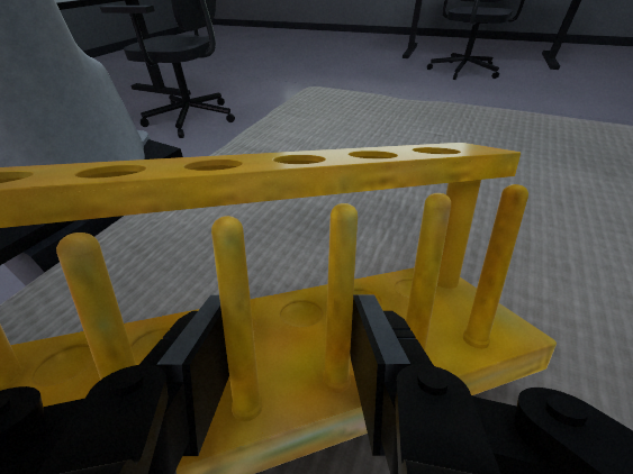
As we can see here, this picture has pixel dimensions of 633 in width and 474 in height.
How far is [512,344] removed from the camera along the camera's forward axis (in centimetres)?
12.6

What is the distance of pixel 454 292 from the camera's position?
0.521 feet

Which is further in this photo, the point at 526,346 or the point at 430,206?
the point at 526,346

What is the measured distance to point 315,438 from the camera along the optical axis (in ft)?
0.32

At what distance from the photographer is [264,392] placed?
0.10m

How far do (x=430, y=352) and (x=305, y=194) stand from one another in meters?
0.08

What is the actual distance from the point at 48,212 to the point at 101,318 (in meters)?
0.04

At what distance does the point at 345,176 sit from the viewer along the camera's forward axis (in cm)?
10.6

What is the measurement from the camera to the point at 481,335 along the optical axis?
122 millimetres

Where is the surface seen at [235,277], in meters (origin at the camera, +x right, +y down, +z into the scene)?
(-0.020, 0.010, 0.075)

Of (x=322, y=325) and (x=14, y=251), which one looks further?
(x=14, y=251)

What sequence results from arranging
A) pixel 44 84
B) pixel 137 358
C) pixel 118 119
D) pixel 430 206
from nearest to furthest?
pixel 430 206 → pixel 137 358 → pixel 44 84 → pixel 118 119

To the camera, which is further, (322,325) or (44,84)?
(44,84)

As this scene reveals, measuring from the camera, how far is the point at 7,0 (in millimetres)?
175

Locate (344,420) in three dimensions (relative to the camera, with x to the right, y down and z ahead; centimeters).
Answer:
(0.9, 5.8, 9.9)

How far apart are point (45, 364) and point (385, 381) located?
0.13 m

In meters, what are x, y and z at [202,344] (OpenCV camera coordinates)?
(-0.025, 0.024, 0.069)

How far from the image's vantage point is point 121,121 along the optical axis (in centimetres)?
27.4

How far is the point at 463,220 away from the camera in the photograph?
147 mm

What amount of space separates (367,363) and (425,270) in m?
0.04

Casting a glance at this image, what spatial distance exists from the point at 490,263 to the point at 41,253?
0.28 meters

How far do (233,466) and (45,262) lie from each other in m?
0.23

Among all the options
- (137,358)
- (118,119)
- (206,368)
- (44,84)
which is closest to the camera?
(206,368)
